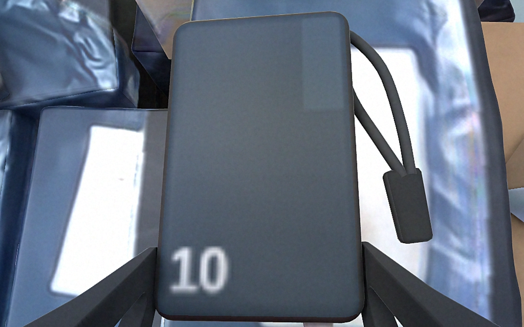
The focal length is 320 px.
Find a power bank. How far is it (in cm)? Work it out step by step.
Location: (280, 166)
Edge pixels: (290, 322), (305, 12)
Size in pixels = √((305 − 290)² + (322 − 12)²) = 310 px
Actual size ≈ 10.6 cm
Depth = focal length × actual size / size in pixels = 320 × 10.6 / 310 = 10.9 cm
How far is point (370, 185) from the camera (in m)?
0.220
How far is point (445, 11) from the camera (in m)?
0.248
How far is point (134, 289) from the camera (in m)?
0.090
